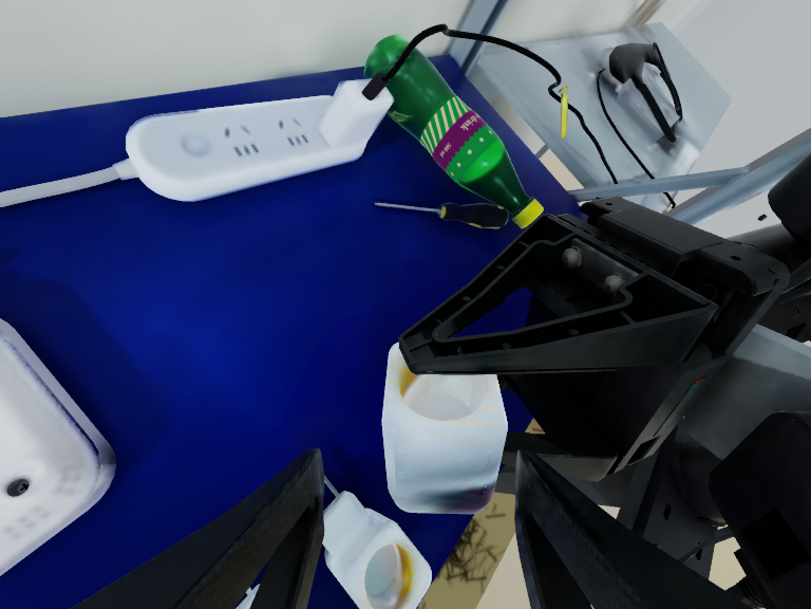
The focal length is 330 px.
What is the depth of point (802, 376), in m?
0.095
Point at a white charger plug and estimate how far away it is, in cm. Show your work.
Location: (347, 127)
Opposite edges: (331, 99), (375, 128)
Apparent span = sqrt((375 - 331)^2 + (128 - 99)^2) = 53 px
Actual span: about 4.3 cm
Depth = focal length * actual span / apparent span = 330 * 4.3 / 53 = 26.8 cm
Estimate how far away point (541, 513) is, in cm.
7.1
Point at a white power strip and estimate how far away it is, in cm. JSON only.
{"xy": [171, 142], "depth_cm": 21.9}
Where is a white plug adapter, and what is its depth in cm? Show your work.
Location: (404, 579)
Opposite edges: (331, 572), (395, 522)
Apparent span = sqrt((395 - 331)^2 + (572 - 522)^2) = 81 px
Actual span: about 4.0 cm
Depth = focal length * actual span / apparent span = 330 * 4.0 / 81 = 16.3 cm
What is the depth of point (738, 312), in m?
0.098
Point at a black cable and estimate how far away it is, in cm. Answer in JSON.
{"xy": [370, 92], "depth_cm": 24.3}
